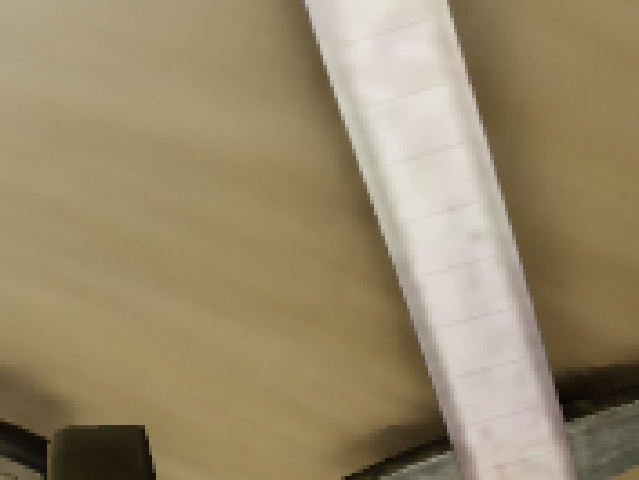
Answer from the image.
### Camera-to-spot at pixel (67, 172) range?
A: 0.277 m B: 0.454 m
A

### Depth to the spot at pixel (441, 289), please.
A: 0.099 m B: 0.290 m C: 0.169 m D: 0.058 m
B

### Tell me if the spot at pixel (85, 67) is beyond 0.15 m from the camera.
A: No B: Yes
B

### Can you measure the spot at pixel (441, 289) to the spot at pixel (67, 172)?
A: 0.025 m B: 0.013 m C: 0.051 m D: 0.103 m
C

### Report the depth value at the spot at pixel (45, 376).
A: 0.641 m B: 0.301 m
B

